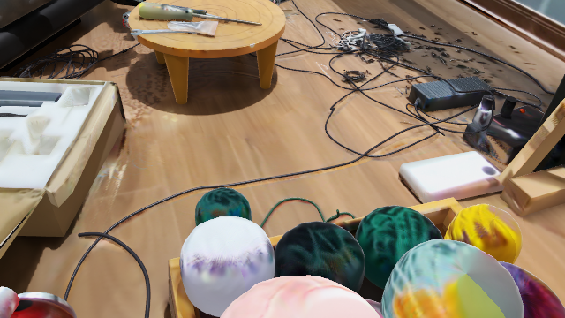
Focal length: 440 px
Query: Work out how far the brown cardboard box @ [71, 188] is from the camera's viewpoint.
a. 0.195 m
b. 0.647 m
c. 0.107 m
d. 0.355 m
Result: b
Query: Work out which of the spot at [47, 1] and the wooden frame stand @ [524, 196] is closer to the camera.
a. the spot at [47, 1]
b. the wooden frame stand @ [524, 196]
Result: b
Query: Is the white power bank @ [457, 184] at less than 1 m from the camera?
a. Yes
b. No
Result: a
Query: what depth is the spot at [147, 11] at
a. 0.150 m
b. 0.941 m
c. 0.277 m
d. 0.510 m
Result: b
